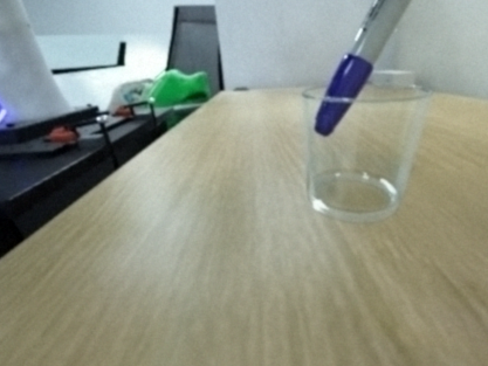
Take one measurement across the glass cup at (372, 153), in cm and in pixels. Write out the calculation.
Real size ≈ 6.9 cm
Edges: (305, 153), (414, 153)
Apparent size = 414 − 305 = 109 px
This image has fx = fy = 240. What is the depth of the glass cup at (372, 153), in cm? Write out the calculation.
Distance from the camera = focal length × real size ÷ apparent size = 240 × 6.9 ÷ 109 = 15.2 cm
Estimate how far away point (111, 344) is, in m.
0.103
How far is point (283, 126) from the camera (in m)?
0.439
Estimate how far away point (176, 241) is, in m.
0.163
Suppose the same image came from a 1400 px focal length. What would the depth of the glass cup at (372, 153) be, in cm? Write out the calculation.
Distance from the camera = focal length × real size ÷ apparent size = 1400 × 6.9 ÷ 109 = 88.6 cm
